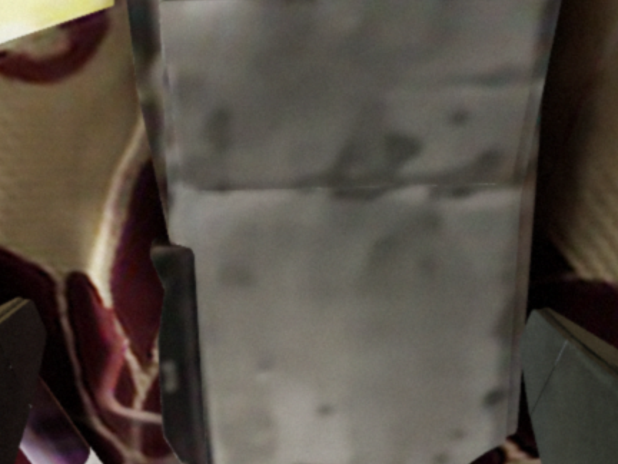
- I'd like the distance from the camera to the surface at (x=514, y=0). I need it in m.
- Approximately 0.141m
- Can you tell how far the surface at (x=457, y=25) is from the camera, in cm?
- Approximately 14.3cm
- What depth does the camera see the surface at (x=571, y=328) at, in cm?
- Approximately 13.4cm
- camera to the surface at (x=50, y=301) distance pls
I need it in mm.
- Approximately 181mm
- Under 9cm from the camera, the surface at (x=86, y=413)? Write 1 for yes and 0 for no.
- 0
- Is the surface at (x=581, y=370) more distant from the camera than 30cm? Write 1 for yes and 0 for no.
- 0
